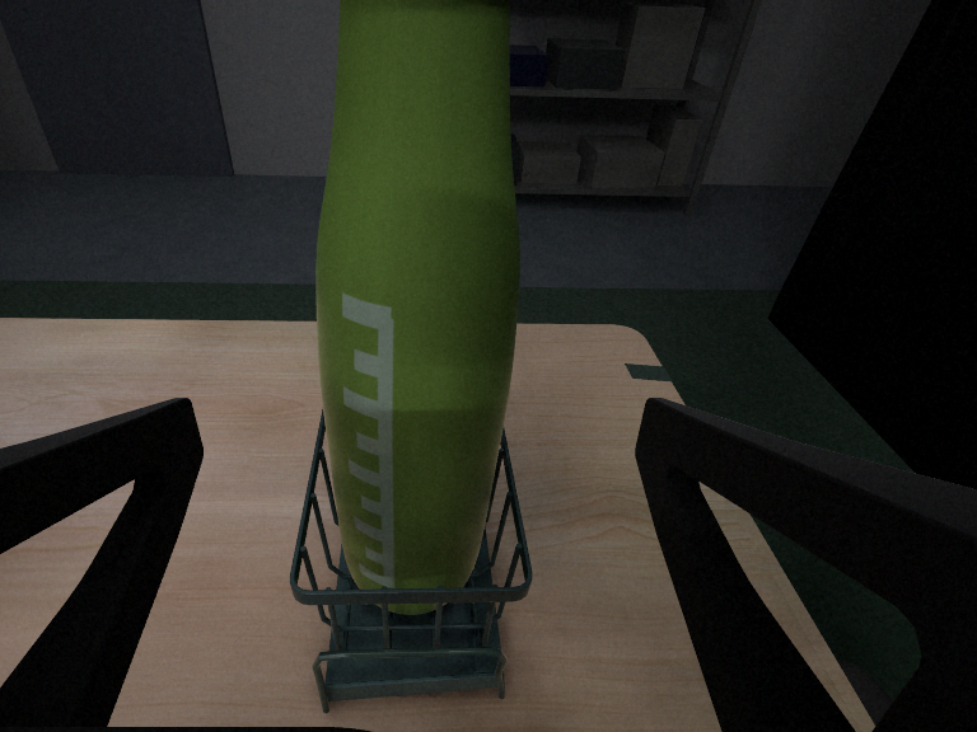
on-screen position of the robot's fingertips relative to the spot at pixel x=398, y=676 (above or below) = above
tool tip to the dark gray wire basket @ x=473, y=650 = 15.8 cm
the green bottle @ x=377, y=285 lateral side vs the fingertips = left
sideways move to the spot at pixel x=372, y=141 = 1.2 cm left
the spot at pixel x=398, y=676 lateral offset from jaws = 1.4 cm left
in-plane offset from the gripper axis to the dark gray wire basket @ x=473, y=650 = 1.9 cm right, 14.9 cm down
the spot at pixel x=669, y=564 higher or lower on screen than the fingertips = lower
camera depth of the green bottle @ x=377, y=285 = 14.5 cm
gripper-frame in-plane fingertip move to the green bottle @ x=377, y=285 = 1.2 cm left, 1.2 cm up
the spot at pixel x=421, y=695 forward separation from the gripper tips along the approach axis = 6.3 cm
